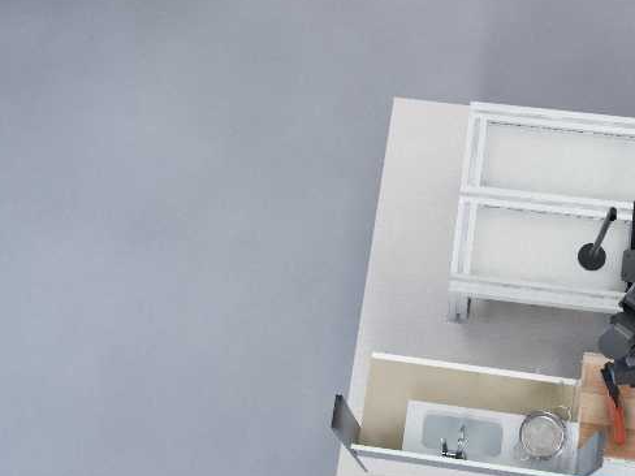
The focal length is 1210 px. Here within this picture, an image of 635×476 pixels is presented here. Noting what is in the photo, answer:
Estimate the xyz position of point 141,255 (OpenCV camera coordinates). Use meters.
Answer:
(-0.459, 0.045, 3.179)

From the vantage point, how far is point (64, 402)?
3.10m

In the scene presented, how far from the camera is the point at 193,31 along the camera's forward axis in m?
3.34

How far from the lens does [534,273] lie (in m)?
2.58

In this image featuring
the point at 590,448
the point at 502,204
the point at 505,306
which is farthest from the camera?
the point at 505,306

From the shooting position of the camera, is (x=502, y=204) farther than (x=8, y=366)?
No

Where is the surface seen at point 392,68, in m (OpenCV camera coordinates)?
(0.202, -0.459, 3.249)

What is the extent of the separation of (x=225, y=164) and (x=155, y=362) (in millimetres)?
552

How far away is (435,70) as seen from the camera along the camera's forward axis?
3234 millimetres

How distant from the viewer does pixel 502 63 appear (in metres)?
3.22

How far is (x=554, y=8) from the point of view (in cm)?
324.7

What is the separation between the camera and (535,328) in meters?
3.02

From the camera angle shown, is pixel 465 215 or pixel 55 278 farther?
pixel 55 278

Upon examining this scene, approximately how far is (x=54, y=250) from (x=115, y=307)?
9.17 inches

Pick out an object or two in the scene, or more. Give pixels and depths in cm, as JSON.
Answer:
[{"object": "silver metal pan", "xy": [536, 431], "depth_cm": 242.5}]

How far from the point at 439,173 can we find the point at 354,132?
0.25 meters

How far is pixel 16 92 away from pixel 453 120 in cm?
120.0

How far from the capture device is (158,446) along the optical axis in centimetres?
304.0
